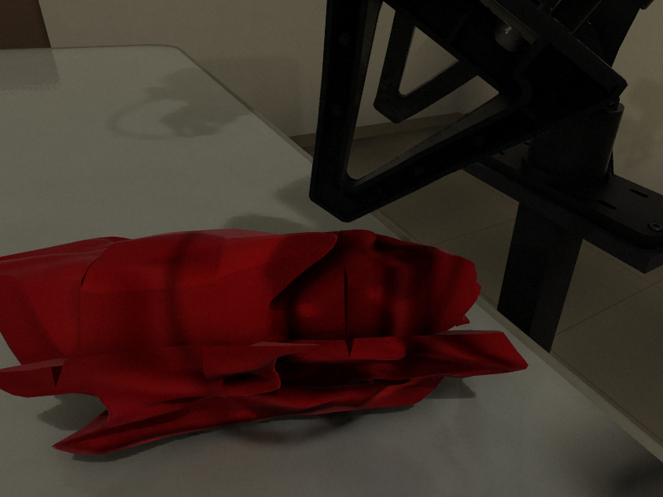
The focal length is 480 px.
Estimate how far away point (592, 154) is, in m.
0.356
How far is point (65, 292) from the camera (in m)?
0.222
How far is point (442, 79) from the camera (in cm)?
21.3
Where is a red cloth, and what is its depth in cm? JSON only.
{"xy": [176, 368], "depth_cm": 20.5}
